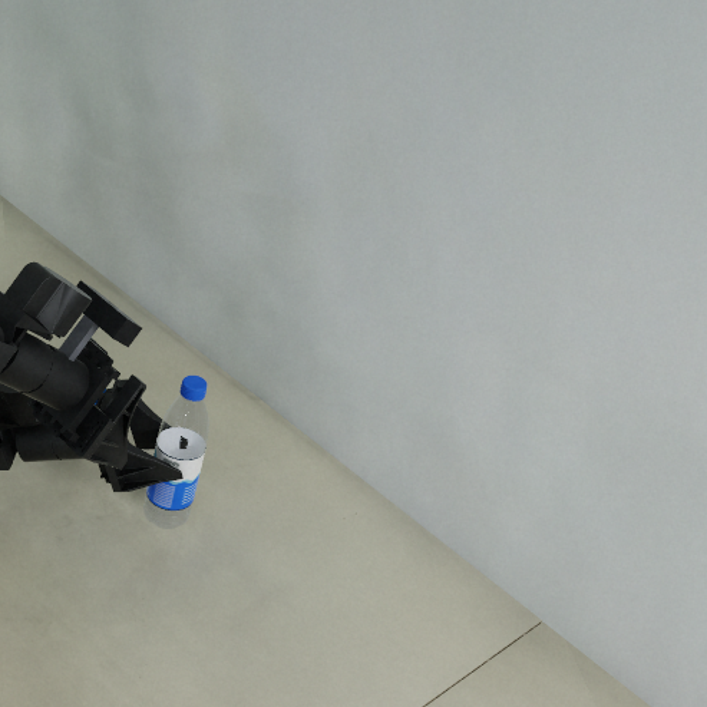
(1) quick q: the water bottle near <172, 508> under 2.6 m from the cam? Yes or no?
Solution: yes
(2) Tell me if the spot at pixel <155, 495> is beyond 2 m from the camera. Yes or no?
Solution: no
(3) How much greater is the camera distance to the spot at pixel <169, 393> than to the spot at pixel <442, 590>?
Solution: 0.30 m
(4) I want to know how far the spot at pixel <300, 580> is from the camera.
Solution: 1.55 m
(5) Depth of the spot at pixel <181, 486> from the viewer?
Solution: 1.55 m
